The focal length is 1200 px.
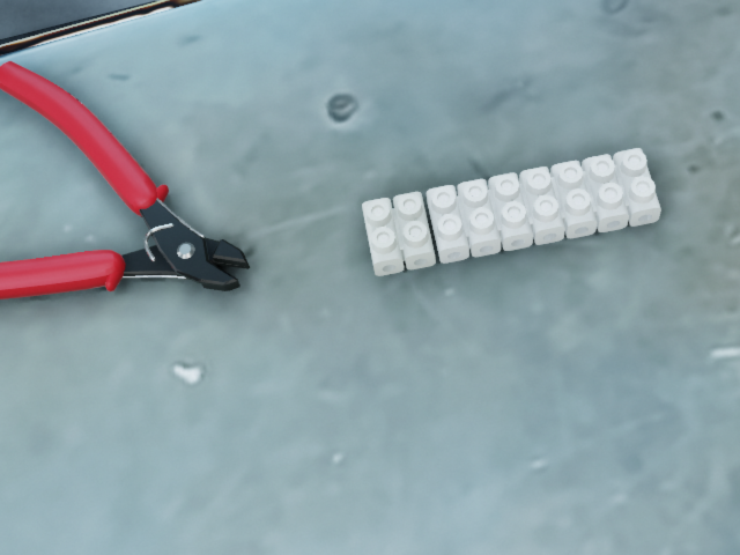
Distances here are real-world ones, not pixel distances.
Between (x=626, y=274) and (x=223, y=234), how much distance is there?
0.139 m

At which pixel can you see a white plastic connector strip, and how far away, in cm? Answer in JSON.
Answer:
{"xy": [530, 217], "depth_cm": 40.1}

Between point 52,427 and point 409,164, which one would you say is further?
point 409,164

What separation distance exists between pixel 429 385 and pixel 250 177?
103 mm

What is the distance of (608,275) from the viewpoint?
1.311 feet

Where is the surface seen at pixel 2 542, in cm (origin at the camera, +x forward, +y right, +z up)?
(38.0, -11.6, -8.4)

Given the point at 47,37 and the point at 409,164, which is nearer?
the point at 409,164

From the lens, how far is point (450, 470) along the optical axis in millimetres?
376

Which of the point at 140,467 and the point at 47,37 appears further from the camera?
the point at 47,37

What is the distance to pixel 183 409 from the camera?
0.393 meters

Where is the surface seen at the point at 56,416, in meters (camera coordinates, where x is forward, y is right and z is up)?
(0.397, -0.104, -0.046)

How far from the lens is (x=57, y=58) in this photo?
461 millimetres

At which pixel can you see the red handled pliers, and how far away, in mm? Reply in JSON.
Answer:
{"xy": [22, 279], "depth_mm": 408}

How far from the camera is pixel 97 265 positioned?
0.407 m

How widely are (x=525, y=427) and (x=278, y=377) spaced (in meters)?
0.082

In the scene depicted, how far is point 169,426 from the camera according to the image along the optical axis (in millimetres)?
391

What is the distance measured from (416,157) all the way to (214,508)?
14.1 cm

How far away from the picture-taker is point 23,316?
41.4 centimetres

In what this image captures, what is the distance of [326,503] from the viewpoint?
1.231 ft
